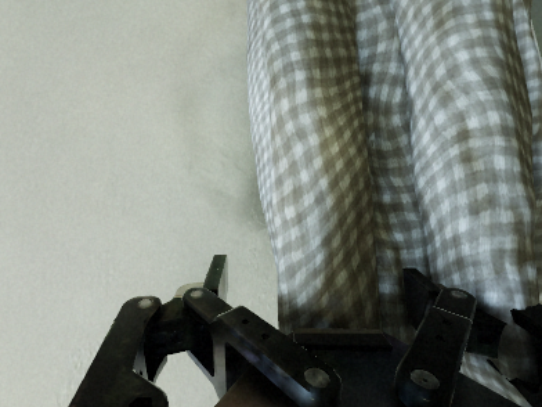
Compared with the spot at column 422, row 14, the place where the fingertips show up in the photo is lower.
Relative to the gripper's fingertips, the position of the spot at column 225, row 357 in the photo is lower.
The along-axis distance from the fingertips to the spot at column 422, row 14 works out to 0.9 centimetres.
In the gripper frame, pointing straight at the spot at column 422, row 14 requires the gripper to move up.
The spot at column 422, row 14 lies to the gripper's right.
